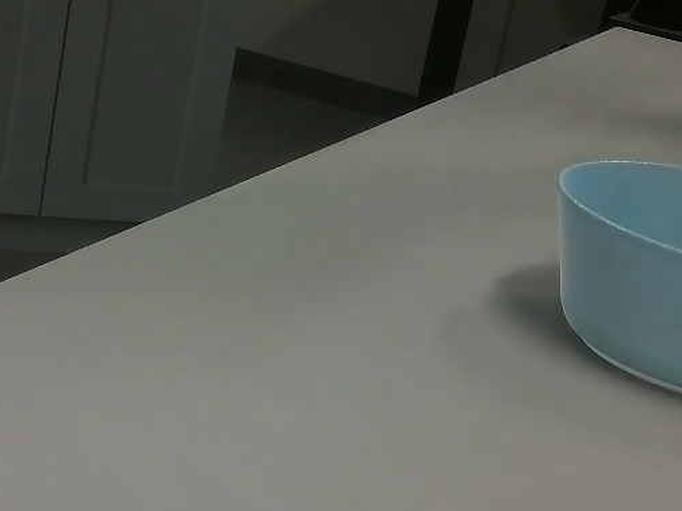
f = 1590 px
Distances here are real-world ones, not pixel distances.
Straight-line distance, the spot at (x=452, y=195) to the spot at (x=642, y=383): eighteen centimetres.
In the depth comparison of the spot at (x=386, y=152) and the spot at (x=642, y=383), the closer one is the spot at (x=642, y=383).
The spot at (x=493, y=495) lies at a distance from the spot at (x=601, y=371) of about eleven centimetres.
From where the picture was taken, the spot at (x=601, y=371) is about fifty-one centimetres away.
From the spot at (x=386, y=152) to the spot at (x=211, y=476) it is thirty-five centimetres.
The spot at (x=211, y=476) sits thirty-eight centimetres from the camera.
From the viewpoint of this photo, the spot at (x=493, y=495) is forty-one centimetres away.
From the camera's viewpoint, the closer of the spot at (x=452, y=195) and the spot at (x=0, y=327) is the spot at (x=0, y=327).
